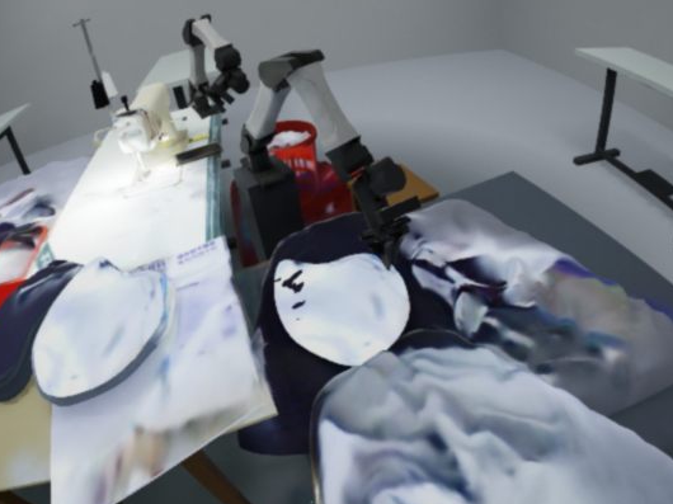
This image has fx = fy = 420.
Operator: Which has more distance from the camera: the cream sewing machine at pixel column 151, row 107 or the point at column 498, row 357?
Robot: The cream sewing machine at pixel column 151, row 107
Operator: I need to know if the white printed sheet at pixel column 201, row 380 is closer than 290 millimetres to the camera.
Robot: Nope
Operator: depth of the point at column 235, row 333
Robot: 689 millimetres
